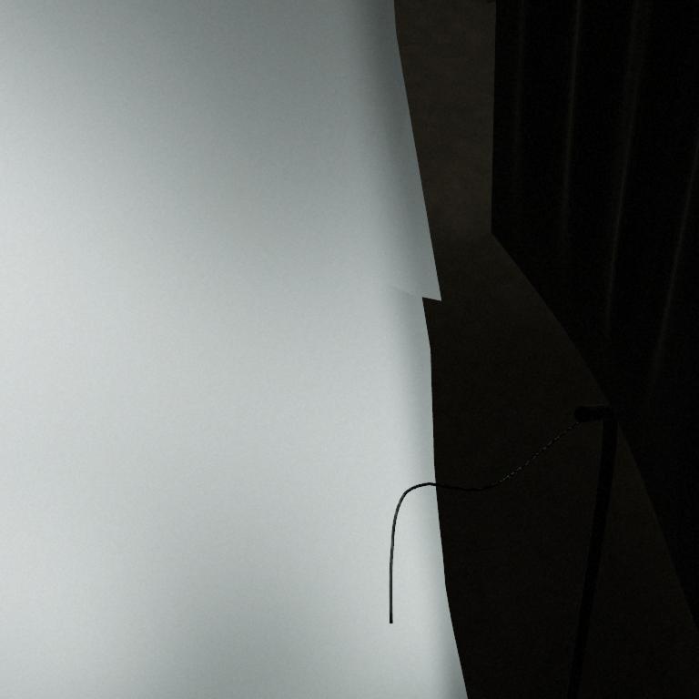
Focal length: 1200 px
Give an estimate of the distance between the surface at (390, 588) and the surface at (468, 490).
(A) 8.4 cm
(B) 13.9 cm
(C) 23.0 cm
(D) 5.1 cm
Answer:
B
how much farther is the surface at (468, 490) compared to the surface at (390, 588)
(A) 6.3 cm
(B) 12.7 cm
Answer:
B
